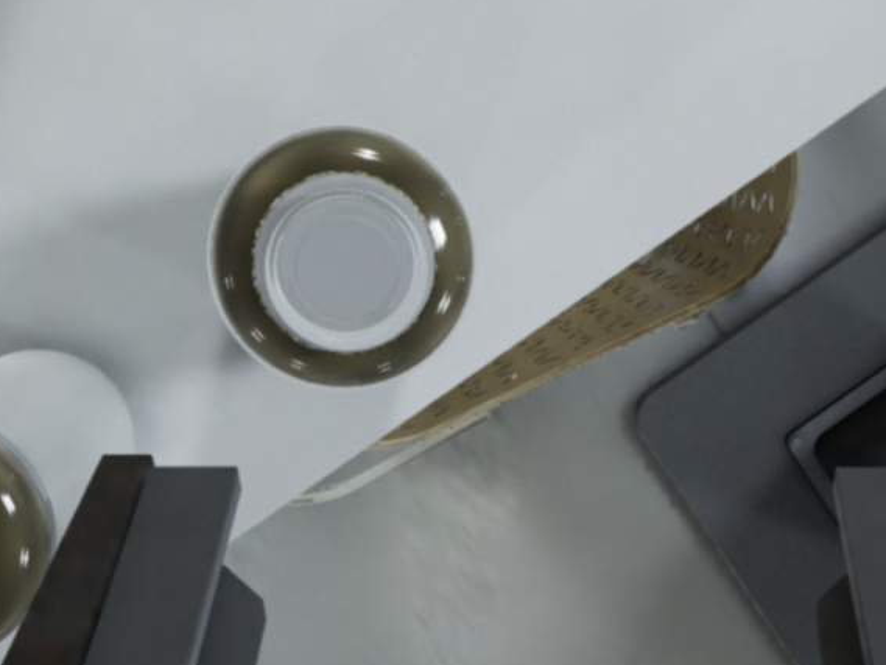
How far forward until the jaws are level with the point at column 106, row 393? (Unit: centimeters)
Approx. 15.5 centimeters
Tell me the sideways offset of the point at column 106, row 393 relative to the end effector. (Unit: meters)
0.099 meters left
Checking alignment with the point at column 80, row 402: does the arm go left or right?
Left
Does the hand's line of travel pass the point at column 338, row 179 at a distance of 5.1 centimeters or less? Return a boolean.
True
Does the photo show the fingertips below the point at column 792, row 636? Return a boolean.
False
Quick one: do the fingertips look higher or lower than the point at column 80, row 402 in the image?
Lower
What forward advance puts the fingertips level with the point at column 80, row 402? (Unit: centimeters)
Approx. 13.2 centimeters
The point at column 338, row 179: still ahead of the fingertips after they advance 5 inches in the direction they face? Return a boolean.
False
